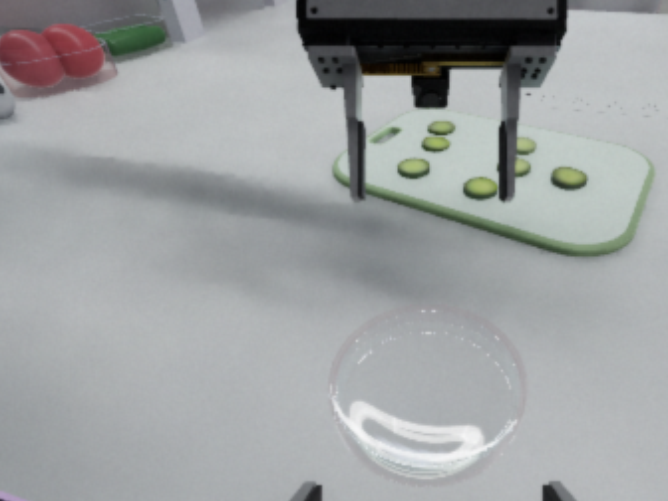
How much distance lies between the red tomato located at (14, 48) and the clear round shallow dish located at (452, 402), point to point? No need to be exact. 0.75 m or so.
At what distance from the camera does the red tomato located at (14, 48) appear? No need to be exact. About 0.70 m.
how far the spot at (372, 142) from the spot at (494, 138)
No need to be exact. It comes to 0.13 m.
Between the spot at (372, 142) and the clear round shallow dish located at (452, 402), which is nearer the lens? The closer one is the clear round shallow dish located at (452, 402).
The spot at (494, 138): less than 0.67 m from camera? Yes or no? Yes.
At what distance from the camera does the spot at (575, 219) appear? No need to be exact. 0.33 m or so.
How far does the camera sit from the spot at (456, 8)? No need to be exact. It's roughly 0.24 m from the lens.
